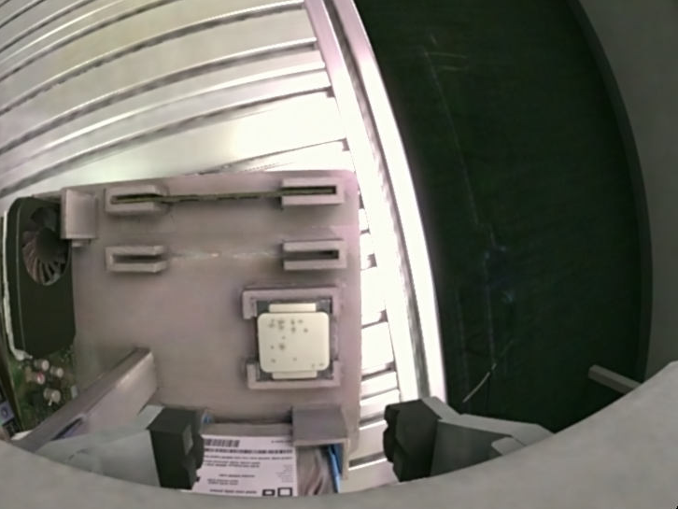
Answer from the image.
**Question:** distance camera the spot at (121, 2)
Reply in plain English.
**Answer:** It's 175 mm away.

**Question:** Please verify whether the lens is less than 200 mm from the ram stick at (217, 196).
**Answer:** Yes.

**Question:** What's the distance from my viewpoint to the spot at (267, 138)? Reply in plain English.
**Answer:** It's about 205 mm away.

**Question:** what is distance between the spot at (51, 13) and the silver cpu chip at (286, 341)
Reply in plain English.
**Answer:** Looks like 359 mm.

